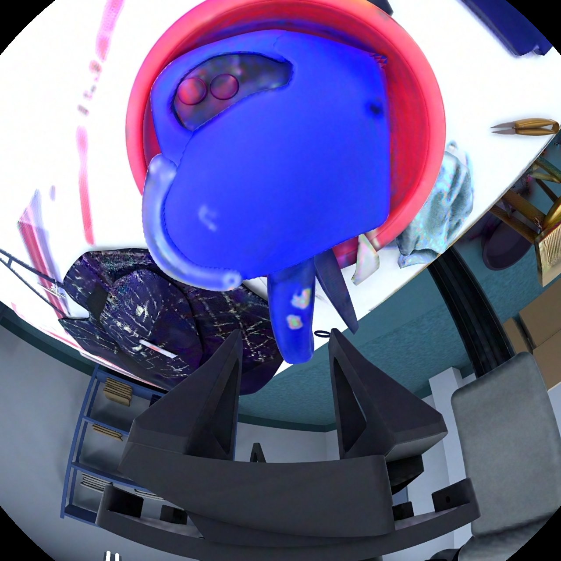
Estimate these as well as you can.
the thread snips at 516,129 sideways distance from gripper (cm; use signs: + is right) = +19.7
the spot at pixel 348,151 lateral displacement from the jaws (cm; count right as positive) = +3.1
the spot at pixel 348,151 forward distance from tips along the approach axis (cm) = 3.6
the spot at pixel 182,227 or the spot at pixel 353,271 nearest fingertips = spot at pixel 182,227
